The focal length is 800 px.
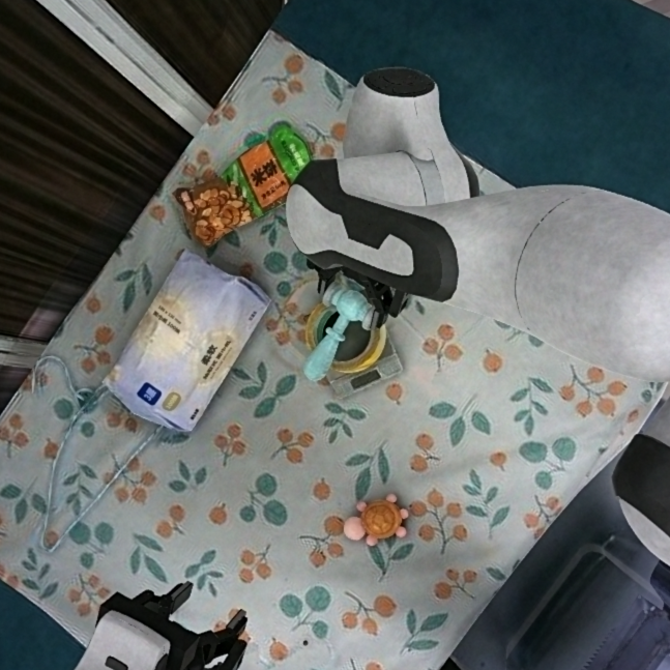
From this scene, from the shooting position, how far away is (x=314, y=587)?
108.0cm

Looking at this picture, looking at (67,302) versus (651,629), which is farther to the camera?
(67,302)

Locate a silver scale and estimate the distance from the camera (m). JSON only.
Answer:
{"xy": [382, 372], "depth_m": 1.077}

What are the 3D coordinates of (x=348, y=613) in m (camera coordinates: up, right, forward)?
(-0.370, 0.018, 1.065)

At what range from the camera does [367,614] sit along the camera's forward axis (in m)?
1.059

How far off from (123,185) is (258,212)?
40.4 cm

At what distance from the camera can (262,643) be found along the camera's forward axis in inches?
42.87

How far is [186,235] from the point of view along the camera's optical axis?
117.9 centimetres

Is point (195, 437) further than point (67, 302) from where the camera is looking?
No

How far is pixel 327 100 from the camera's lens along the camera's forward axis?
1.148 m

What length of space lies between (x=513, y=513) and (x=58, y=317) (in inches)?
37.42

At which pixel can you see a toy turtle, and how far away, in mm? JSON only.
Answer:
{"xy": [387, 517], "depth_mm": 1042}

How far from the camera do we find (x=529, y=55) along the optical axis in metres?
1.085

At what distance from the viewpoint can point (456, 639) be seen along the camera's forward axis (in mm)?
1029

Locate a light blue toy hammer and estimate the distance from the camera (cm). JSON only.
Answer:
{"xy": [355, 304], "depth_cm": 100.3}

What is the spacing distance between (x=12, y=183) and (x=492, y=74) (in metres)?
0.717

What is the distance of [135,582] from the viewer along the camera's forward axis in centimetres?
114.2

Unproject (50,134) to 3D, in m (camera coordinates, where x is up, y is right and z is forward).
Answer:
(0.299, -0.424, 1.197)

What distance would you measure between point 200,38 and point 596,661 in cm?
117.1
